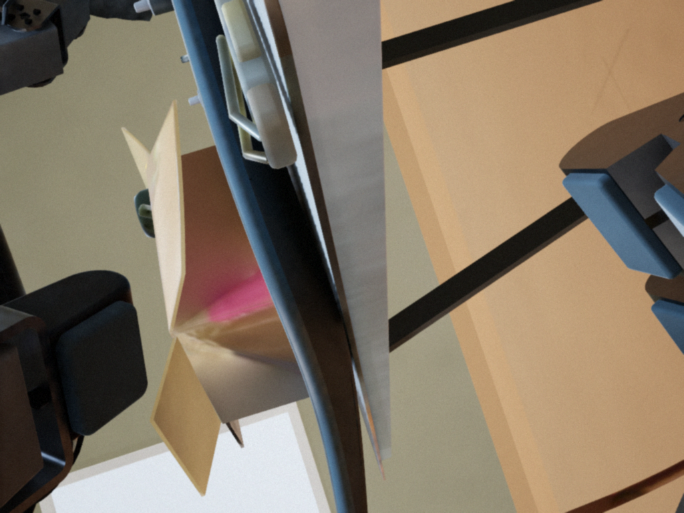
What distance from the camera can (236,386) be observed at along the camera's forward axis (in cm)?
64.1

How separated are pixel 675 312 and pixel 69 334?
110mm

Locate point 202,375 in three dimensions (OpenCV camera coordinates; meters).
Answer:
(-0.107, 0.091, 0.621)

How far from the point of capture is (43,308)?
0.496 ft

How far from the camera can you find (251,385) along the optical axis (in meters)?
0.644

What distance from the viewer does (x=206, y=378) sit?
625mm

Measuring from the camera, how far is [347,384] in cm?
29.9

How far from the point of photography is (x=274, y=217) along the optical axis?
27.2 centimetres

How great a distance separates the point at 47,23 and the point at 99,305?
0.352 metres

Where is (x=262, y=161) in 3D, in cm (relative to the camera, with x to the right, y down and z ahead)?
(-1.6, -1.9, 16.4)

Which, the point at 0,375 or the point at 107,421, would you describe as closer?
the point at 0,375

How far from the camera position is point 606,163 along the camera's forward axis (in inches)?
5.34

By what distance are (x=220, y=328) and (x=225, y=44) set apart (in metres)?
0.428

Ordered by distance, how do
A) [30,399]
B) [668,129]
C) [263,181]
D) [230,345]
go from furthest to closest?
[230,345] → [263,181] → [30,399] → [668,129]

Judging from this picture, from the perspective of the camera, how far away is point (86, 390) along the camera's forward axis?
5.86 inches

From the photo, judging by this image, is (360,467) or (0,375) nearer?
(0,375)

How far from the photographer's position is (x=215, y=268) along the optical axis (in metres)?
0.608

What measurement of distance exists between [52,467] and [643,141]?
12.0 centimetres

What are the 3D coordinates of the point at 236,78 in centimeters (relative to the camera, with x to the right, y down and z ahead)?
(-2.4, -4.1, 18.5)

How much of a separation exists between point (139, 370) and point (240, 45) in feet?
0.224

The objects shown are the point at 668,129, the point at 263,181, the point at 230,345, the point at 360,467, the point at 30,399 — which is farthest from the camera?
the point at 230,345

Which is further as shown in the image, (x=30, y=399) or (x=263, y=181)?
(x=263, y=181)

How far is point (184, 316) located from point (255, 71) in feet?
1.443
